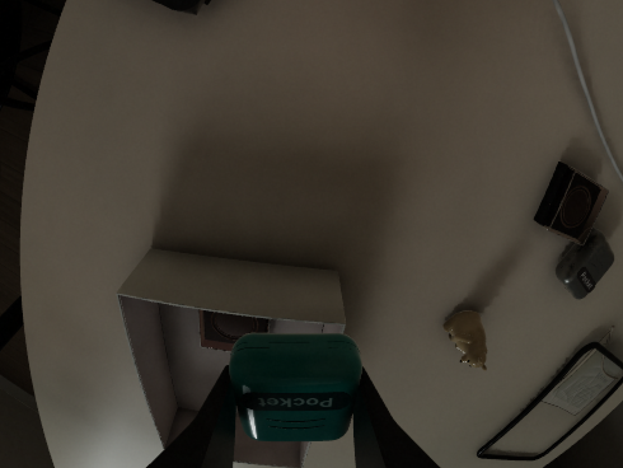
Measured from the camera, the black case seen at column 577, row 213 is 165mm away.
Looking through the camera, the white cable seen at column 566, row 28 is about 114mm away.
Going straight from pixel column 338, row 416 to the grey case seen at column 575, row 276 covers 194mm.
